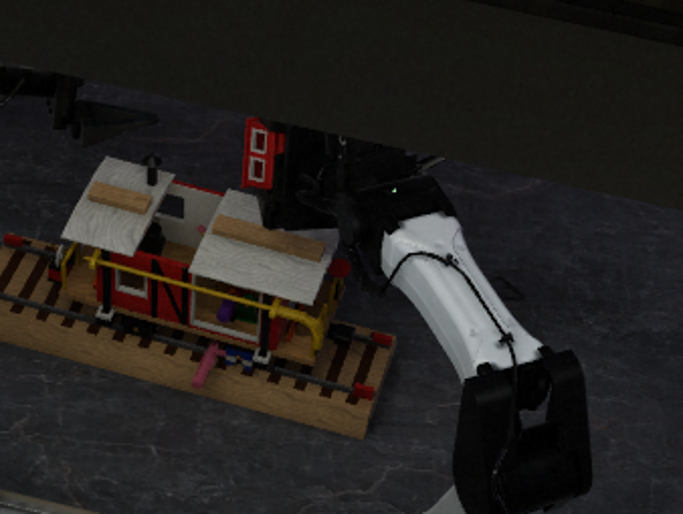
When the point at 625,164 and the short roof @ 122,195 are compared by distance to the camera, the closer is the point at 625,164.
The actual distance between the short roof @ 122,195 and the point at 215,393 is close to 0.23 meters.
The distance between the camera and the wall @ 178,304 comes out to 1.83 meters.
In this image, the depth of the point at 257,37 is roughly 0.90 meters.
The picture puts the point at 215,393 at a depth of 1.90 meters.
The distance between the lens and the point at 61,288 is 1.87 meters.
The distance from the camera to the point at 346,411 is 1.87 meters.
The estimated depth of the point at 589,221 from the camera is 2.12 meters.
